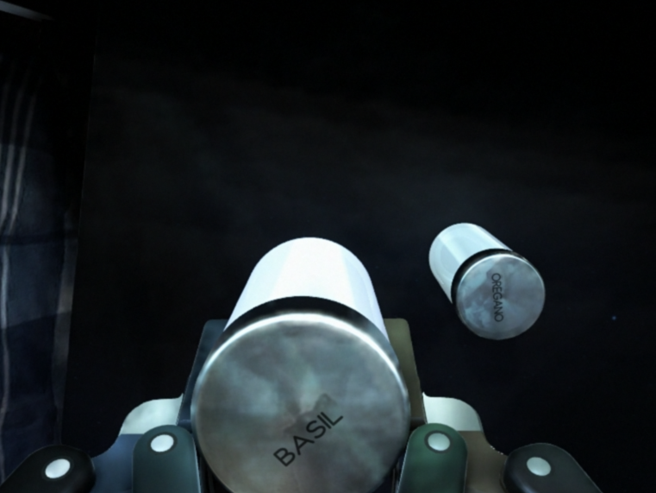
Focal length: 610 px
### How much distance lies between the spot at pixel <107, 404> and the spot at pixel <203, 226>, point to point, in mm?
139

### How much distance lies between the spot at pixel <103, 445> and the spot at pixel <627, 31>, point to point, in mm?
421

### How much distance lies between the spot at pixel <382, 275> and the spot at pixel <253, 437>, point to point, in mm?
271

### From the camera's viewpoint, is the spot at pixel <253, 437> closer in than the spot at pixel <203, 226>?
Yes.

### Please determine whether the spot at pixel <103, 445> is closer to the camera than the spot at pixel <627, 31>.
No.

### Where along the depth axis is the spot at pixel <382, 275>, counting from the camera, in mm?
386

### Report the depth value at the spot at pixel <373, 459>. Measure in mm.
122

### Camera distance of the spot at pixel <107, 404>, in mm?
405

